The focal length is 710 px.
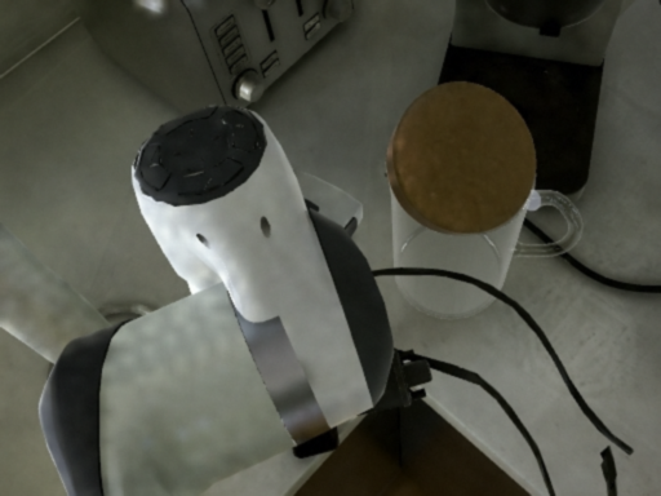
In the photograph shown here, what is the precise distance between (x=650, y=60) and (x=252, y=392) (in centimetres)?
69.7

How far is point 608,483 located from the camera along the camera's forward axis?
0.450 metres

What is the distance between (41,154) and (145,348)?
58.8 cm

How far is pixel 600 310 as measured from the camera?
695 millimetres

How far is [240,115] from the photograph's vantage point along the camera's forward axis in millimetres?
360

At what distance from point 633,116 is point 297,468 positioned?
1.724 ft

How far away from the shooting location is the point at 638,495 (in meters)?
0.620

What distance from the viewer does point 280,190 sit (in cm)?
35.0

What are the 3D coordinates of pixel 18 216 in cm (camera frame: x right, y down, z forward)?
(-35.7, -3.6, 80.8)

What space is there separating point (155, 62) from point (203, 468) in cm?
54.2

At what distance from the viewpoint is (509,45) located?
780mm

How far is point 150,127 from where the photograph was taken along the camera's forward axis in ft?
2.773

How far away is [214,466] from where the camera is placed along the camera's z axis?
0.341m

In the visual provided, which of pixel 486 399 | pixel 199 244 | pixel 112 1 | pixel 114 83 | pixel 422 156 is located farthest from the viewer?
pixel 114 83

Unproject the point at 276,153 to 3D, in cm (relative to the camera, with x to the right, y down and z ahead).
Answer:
(-2.7, -4.7, 35.2)

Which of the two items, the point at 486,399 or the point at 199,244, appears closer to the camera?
the point at 199,244

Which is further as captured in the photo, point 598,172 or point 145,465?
point 598,172
